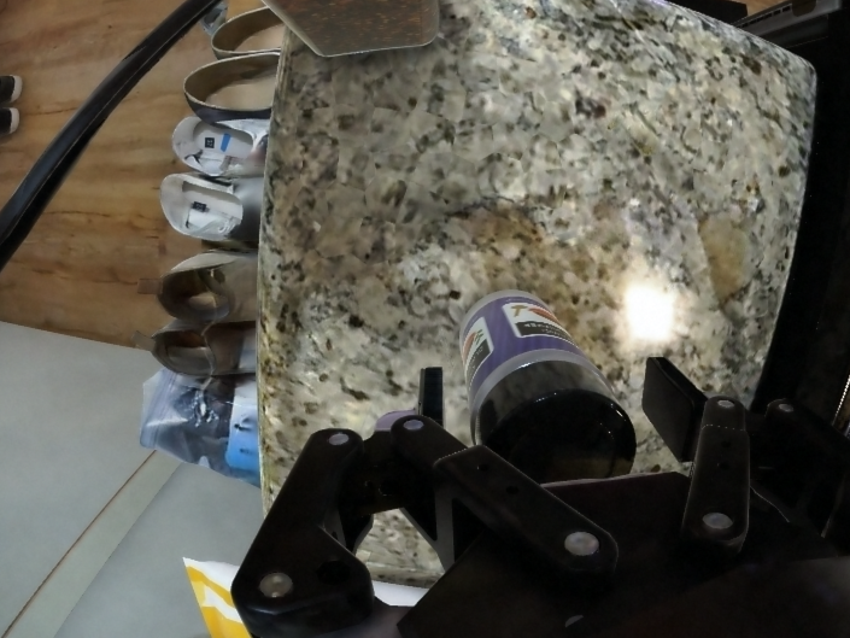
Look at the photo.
What distance along the pointing axis separates the jaws from the spot at pixel (774,258)? For the fingertips to be even with the spot at pixel (774,258), the arm must advance 63mm.
what's the forward distance to the spot at pixel (281,326) from the fingertips along the gripper's pointing direction Along where the gripper points, the separation between its tips and the spot at pixel (281,326) is 58mm.
how far to the spot at pixel (672,66) from gripper tips in each direction In the tool frame, the spot at pixel (672,66) is offset from the fingertips by 74mm to the right, 130mm up and 64mm forward.
Looking through the gripper camera, what's the vertical distance between the gripper's aim line and the spot at pixel (281,326)? In the gripper's frame, the spot at pixel (281,326)'s up/down displacement from the approach line is 1mm up.
I need to line up with the spot at pixel (774,258). How far sideways? To be in line with the spot at pixel (774,258), the fingertips should slide 144mm to the right.
What side-to-side motion aligns the claw with the spot at pixel (281,326)? The sideways correction needed to align the end effector with the spot at pixel (281,326) is 116mm to the left.
